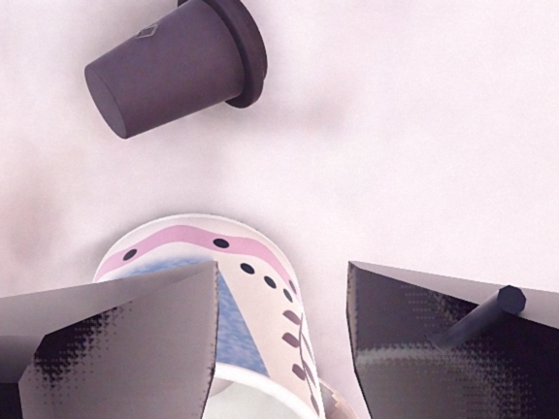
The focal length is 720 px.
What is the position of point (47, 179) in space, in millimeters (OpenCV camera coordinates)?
(-78, -10, 242)

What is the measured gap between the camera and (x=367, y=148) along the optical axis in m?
0.241

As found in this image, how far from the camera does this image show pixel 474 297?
7.4 centimetres

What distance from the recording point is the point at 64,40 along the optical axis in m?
0.216

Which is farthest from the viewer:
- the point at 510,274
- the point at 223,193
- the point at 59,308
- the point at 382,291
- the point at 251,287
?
the point at 510,274

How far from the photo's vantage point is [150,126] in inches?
7.47

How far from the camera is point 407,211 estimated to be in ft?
0.838

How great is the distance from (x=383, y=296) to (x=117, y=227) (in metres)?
0.173

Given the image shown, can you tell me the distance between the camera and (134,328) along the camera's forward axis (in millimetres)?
72

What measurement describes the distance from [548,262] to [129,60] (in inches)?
6.80

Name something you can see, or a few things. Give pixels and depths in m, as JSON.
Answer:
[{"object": "coffee capsule", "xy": [191, 63], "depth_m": 0.185}]

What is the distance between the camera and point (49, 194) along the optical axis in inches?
9.67

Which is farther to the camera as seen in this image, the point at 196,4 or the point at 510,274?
the point at 510,274

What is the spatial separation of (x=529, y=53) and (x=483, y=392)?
0.179m

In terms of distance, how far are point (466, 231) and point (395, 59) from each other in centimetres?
7.2

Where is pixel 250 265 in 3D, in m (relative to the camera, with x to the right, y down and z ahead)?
(-0.009, 0.018, 0.232)

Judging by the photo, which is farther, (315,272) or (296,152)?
(315,272)

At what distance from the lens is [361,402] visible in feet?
0.980
